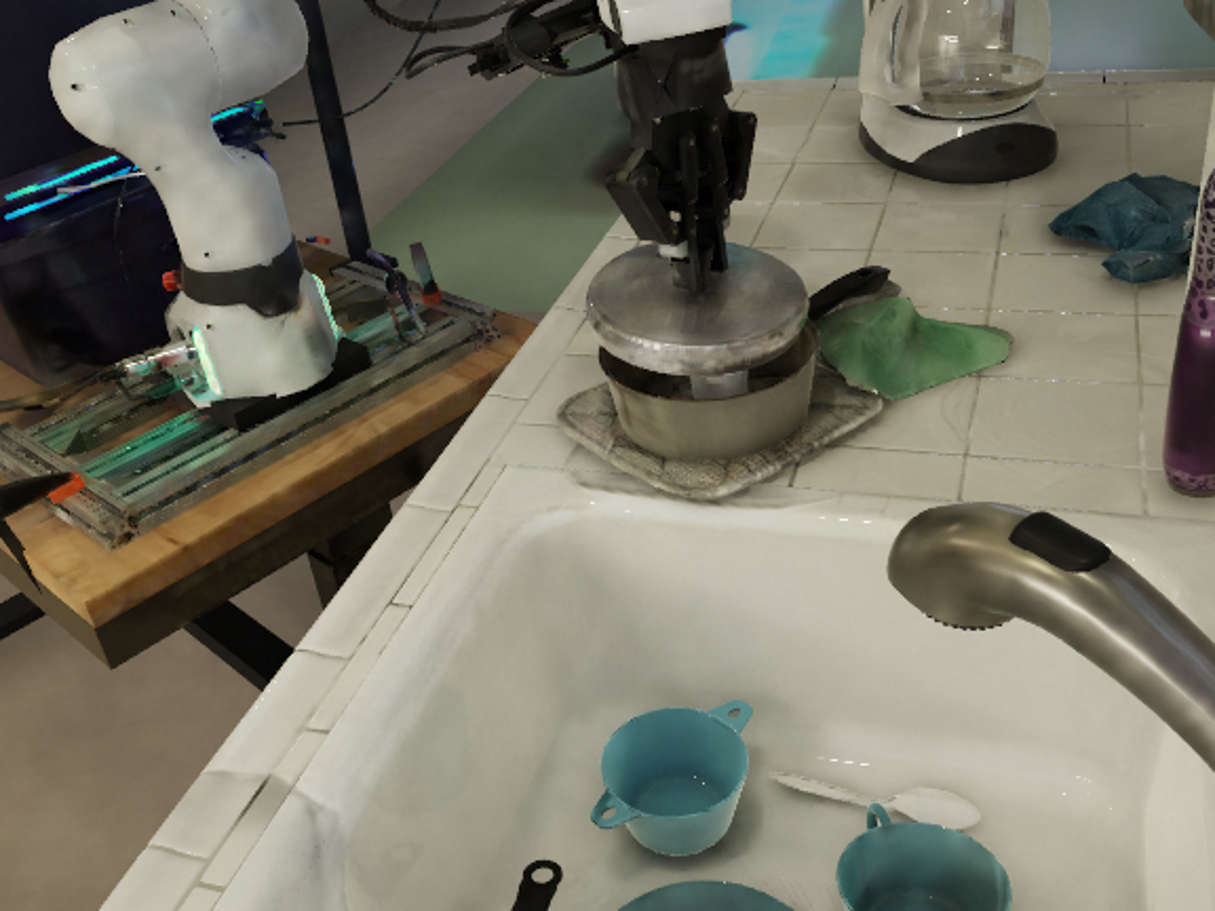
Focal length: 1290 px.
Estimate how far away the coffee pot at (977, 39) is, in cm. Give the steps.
True size ≈ 18.8 cm
Edge pixels: (861, 59), (1050, 59)
Apparent size = 1050 − 861 = 189 px
Distance = focal length × true size ÷ apparent size = 1290 × 18.8 ÷ 189 = 128.3 cm
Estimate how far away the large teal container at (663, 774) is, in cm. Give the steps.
True size ≈ 10.0 cm
Edge pixels: (658, 851), (684, 709)
Apparent size = √((684 − 658)² + (851 − 709)²) = 144 px
Distance = focal length × true size ÷ apparent size = 1290 × 10.0 ÷ 144 = 89.6 cm
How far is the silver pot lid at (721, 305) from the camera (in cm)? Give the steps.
True size ≈ 15.1 cm
Edge pixels: (586, 305), (807, 305)
Apparent size = 807 − 586 = 221 px
Distance = focal length × true size ÷ apparent size = 1290 × 15.1 ÷ 221 = 88.1 cm
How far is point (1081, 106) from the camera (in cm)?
143.4
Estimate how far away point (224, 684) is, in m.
2.195
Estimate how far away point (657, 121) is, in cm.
81.0
